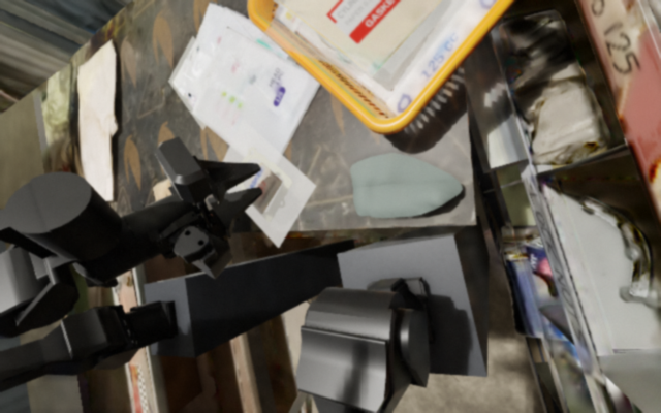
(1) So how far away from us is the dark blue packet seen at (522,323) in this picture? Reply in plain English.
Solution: The camera depth at the dark blue packet seen at (522,323) is 52.8 cm.
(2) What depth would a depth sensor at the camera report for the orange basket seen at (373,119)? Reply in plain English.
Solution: The distance from the camera to the orange basket seen at (373,119) is 26.7 cm.
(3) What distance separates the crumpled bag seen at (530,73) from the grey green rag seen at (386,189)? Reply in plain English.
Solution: A string stretched from the crumpled bag seen at (530,73) to the grey green rag seen at (386,189) would measure 23.3 cm.
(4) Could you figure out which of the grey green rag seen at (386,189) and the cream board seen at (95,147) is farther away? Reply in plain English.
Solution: Between the grey green rag seen at (386,189) and the cream board seen at (95,147), the more distant from the lens is the cream board.
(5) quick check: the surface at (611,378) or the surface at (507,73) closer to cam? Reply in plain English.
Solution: Looking at the surface at (611,378) and the surface at (507,73), what sits nearer the lens is the surface at (611,378).
